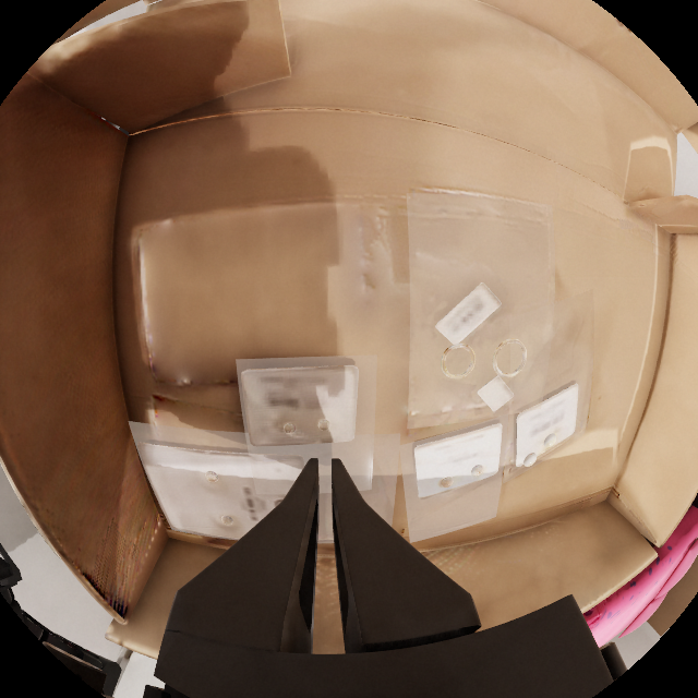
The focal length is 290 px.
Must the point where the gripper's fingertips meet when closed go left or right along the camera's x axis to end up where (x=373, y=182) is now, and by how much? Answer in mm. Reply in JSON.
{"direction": "right", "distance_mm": 17}

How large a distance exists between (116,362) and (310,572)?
0.356 feet

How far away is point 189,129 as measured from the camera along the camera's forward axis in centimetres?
7.7

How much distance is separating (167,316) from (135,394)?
0.127 ft

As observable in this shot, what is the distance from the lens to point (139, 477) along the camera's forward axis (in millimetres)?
105

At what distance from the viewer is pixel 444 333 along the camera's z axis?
3.90 inches

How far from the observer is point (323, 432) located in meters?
0.104

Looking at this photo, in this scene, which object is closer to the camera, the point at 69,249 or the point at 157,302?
the point at 69,249

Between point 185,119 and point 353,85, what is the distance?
0.211 ft

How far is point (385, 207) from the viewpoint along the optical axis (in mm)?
90

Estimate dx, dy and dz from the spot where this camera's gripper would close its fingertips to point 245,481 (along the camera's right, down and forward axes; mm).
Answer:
(-34, 10, 4)

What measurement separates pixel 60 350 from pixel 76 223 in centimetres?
4.3

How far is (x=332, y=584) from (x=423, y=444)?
8.6 cm

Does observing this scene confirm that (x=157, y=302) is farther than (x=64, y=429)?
Yes

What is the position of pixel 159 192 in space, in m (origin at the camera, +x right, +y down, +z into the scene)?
(-0.070, -0.058, 0.082)

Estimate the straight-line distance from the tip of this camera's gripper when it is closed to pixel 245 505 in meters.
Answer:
0.045

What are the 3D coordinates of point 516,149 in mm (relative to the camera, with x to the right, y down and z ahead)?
(68, -81, 86)

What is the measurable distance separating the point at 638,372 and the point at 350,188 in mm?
193

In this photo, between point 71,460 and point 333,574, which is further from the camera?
point 333,574

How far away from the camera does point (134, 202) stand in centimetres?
8.1

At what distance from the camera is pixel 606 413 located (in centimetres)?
12.1

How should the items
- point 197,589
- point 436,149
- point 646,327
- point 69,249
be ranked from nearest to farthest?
point 197,589 < point 69,249 < point 436,149 < point 646,327

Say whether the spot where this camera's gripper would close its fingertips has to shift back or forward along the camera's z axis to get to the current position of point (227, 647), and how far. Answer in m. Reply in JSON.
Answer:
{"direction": "back", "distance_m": 0.082}

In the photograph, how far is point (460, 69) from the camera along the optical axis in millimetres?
69

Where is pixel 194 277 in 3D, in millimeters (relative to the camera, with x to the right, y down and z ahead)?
(-54, -25, 91)

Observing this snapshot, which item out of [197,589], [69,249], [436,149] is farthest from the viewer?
[436,149]

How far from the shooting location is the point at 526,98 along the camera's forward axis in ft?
0.240
